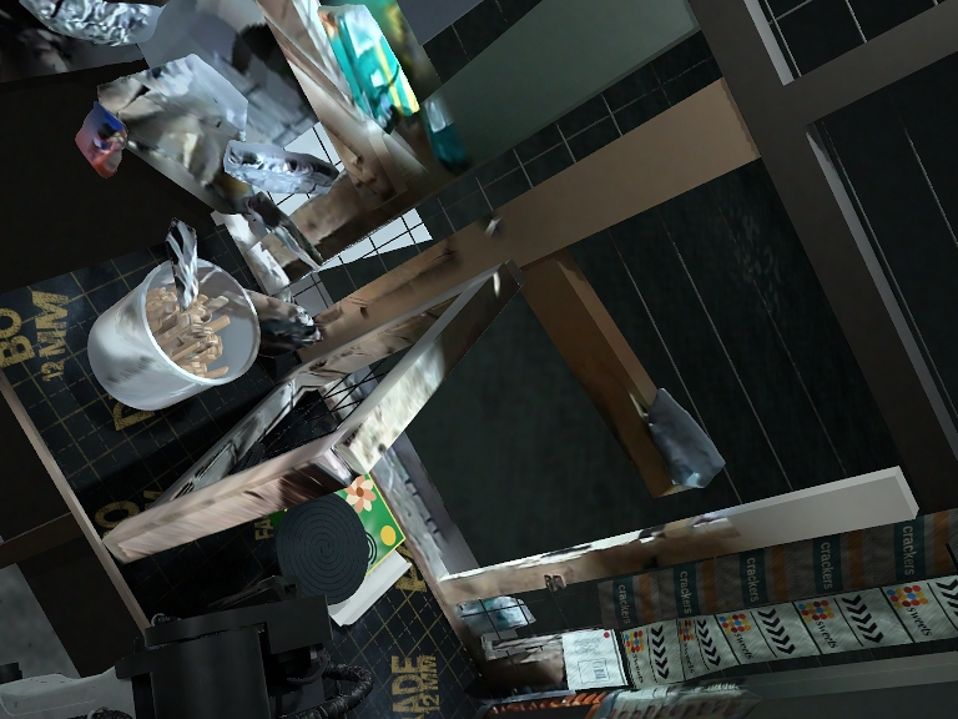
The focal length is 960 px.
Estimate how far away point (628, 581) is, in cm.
100.6
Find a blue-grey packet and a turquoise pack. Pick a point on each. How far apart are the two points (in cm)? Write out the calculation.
Blue-grey packet: pixel (680, 441), depth ≈ 92.8 cm
Turquoise pack: pixel (392, 102), depth ≈ 92.6 cm
Offset in the image plane ≈ 42.8 cm
Depth offset = 92.8 - 92.6 = 0.2 cm
Total distance = sqrt(offset in the image plane^2 + depth offset^2) = sqrt(42.8^2 + 0.2^2) = 42.8 cm
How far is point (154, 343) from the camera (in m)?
0.896
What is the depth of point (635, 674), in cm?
105.0
